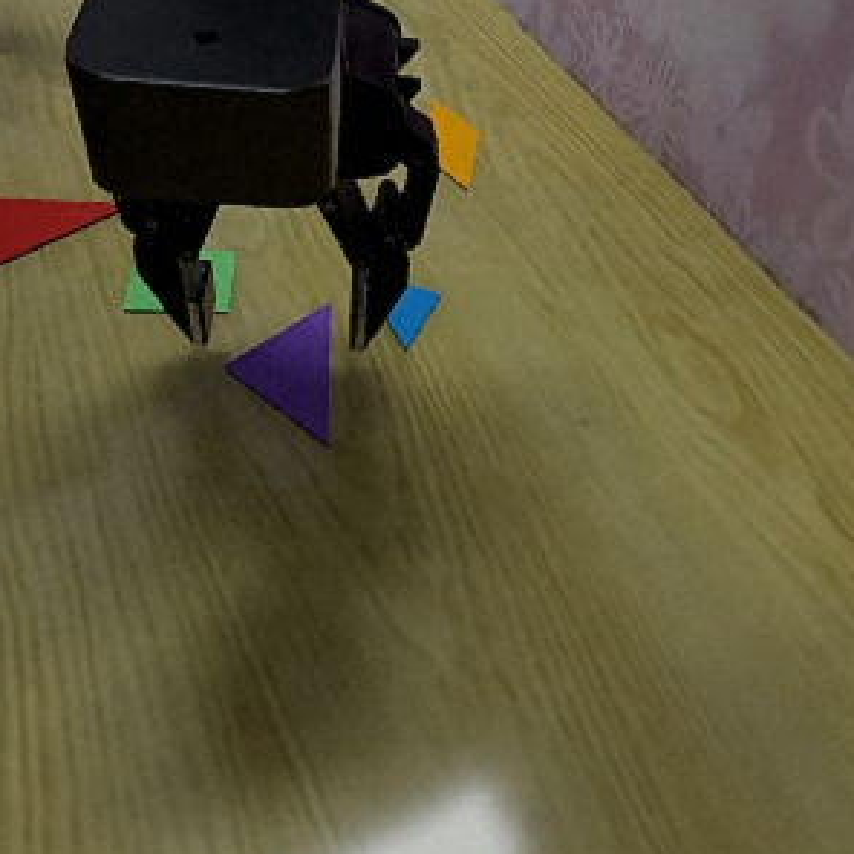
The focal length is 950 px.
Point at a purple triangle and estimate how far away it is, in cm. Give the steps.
Location: (301, 388)
Opposite edges: (228, 372), (328, 375)
Apparent span = √((328 - 228)² + (375 - 372)²) = 100 px
Real span ≈ 4.0 cm
Depth = focal length × real span / apparent span = 950 × 4.0 / 100 = 38.0 cm
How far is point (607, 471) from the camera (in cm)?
38.1
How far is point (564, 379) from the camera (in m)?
0.416
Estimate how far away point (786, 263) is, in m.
0.483
